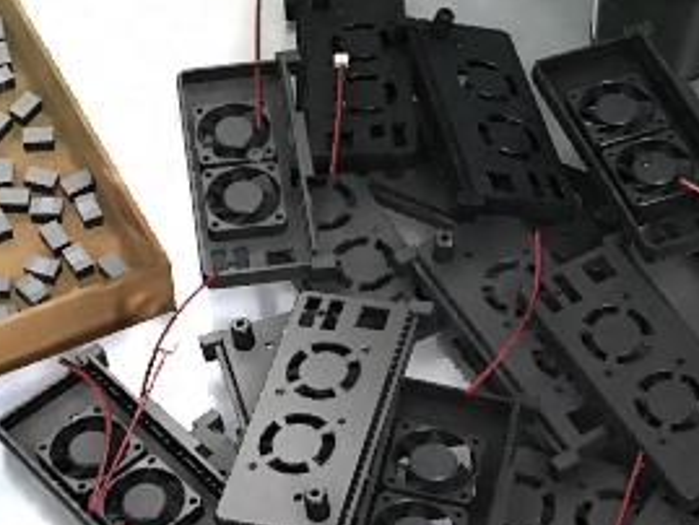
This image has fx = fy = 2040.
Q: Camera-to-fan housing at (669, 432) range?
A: The camera is 91.9 cm from the fan housing at (669, 432).
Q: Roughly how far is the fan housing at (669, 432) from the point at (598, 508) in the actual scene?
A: The distance is about 4.8 cm.
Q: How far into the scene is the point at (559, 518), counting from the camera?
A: It's roughly 92.8 cm from the lens.
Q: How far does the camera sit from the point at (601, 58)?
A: 105.8 cm from the camera.
